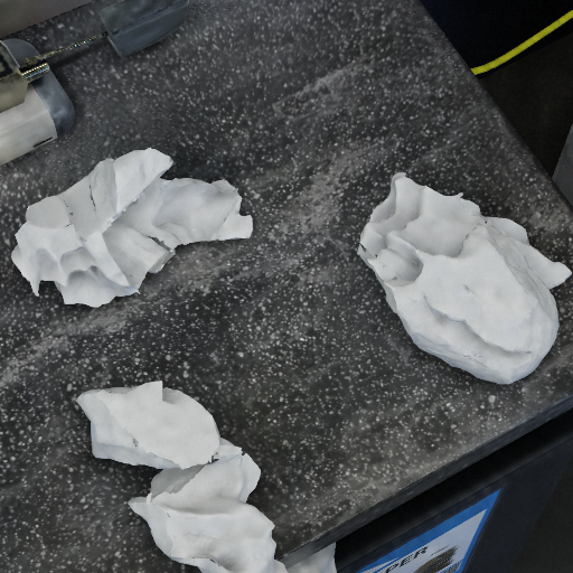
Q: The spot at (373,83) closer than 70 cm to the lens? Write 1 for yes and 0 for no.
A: 0
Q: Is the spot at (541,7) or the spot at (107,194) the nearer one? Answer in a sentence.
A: Of the spot at (541,7) and the spot at (107,194), the one in front from the camera's view is the spot at (107,194).
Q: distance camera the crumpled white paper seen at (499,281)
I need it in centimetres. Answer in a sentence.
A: The crumpled white paper seen at (499,281) appears at a camera distance of 123 cm.
